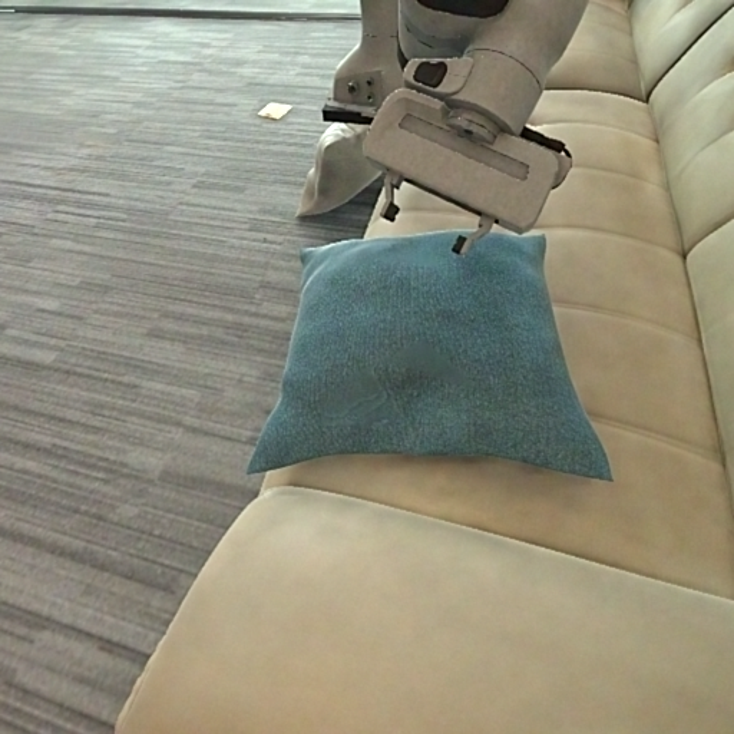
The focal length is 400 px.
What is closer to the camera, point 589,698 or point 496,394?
point 589,698

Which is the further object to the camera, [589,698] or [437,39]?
[437,39]

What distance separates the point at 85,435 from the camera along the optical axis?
3.399 ft

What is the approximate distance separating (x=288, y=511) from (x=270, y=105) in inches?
82.10

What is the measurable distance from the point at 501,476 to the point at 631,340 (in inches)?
12.39

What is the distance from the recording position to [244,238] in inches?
55.79

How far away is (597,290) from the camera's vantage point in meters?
0.675

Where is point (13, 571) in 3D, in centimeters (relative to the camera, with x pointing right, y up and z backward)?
(-75.9, -43.8, -86.9)

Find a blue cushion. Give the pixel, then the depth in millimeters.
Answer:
(452, 330), 483 millimeters

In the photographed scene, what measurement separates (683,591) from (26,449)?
4.356 feet

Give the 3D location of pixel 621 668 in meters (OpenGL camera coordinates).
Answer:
(0.196, -0.233, -0.312)

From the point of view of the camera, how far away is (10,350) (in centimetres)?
120.3

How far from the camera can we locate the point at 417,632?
0.329m

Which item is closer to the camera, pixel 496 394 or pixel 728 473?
pixel 496 394

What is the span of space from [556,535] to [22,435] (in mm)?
1252

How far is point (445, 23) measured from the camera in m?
0.380

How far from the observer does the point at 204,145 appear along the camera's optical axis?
1771 mm

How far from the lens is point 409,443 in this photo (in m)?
0.471
